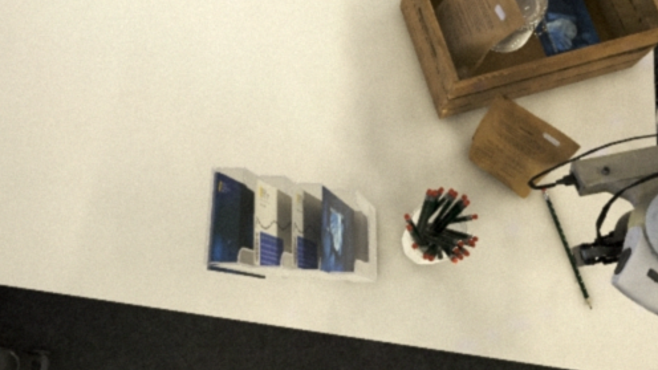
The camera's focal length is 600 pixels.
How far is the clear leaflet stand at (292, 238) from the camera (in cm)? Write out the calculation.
Actual size ~ 12.5 cm
Edge pixels: (289, 278), (297, 183)
Apparent size = sqrt((297 - 289)**2 + (278 - 183)**2) = 95 px
Distance = focal length * actual size / apparent size = 600 * 12.5 / 95 = 78.9 cm
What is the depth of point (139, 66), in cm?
100.9
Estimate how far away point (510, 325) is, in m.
0.889
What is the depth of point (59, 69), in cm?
100.2
